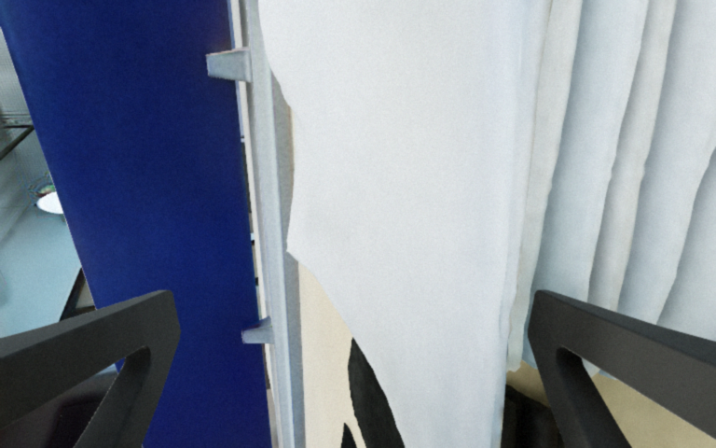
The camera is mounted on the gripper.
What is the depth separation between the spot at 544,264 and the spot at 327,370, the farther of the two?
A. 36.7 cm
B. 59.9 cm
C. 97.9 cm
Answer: B
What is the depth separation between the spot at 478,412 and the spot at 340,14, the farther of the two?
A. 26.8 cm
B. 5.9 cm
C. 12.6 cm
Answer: B
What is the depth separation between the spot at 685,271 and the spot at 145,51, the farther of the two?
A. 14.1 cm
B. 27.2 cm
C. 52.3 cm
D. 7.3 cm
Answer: C
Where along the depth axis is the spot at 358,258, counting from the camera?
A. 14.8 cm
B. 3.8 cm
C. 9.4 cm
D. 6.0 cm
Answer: A
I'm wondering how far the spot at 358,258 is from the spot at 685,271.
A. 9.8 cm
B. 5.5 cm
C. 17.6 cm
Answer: A
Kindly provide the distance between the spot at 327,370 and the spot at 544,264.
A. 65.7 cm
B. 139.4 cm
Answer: A
